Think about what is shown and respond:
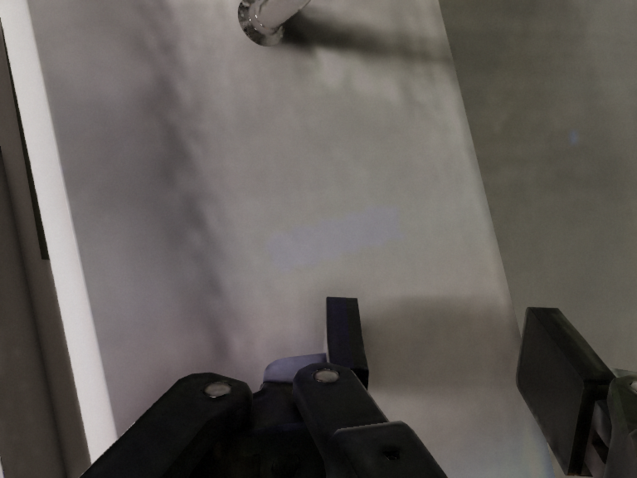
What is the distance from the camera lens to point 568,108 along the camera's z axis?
1.570 ft

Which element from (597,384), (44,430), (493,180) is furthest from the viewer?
(44,430)

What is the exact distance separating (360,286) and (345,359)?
48 millimetres

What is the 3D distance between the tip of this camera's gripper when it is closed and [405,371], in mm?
17

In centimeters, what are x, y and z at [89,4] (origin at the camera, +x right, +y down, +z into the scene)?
(-5.0, -5.1, 15.5)

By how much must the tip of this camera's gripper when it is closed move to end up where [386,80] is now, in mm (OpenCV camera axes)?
(-9, -69, 28)

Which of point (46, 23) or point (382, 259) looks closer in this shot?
point (46, 23)

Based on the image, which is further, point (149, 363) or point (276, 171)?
point (276, 171)

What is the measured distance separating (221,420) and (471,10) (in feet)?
1.258

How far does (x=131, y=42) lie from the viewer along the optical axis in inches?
6.25

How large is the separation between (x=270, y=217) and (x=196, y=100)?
3.2cm

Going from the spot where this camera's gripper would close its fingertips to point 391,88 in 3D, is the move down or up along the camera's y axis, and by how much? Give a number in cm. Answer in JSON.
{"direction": "up", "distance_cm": 6.7}

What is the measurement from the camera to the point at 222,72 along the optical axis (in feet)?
0.562

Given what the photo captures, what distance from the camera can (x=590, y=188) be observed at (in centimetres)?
47.6

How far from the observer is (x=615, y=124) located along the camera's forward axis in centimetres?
50.8

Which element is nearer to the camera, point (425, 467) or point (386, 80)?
point (425, 467)

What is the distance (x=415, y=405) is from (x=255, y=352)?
5.0 centimetres

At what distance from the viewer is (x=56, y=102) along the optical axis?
0.481 feet

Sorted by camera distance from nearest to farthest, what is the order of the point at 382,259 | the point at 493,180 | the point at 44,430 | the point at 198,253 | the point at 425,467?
the point at 425,467 → the point at 198,253 → the point at 382,259 → the point at 493,180 → the point at 44,430

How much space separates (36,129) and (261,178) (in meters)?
0.052

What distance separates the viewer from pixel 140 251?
151mm

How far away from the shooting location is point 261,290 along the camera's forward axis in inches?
6.54

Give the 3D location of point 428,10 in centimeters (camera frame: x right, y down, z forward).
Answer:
(3.4, -7.0, 21.8)

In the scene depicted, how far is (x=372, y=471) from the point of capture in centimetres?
9.4

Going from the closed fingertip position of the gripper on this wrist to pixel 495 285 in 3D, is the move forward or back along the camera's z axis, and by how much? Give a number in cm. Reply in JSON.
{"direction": "forward", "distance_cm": 3.8}

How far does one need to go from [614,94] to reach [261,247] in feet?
1.406

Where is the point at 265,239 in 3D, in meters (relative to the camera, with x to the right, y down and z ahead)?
(-0.013, 0.000, 0.169)
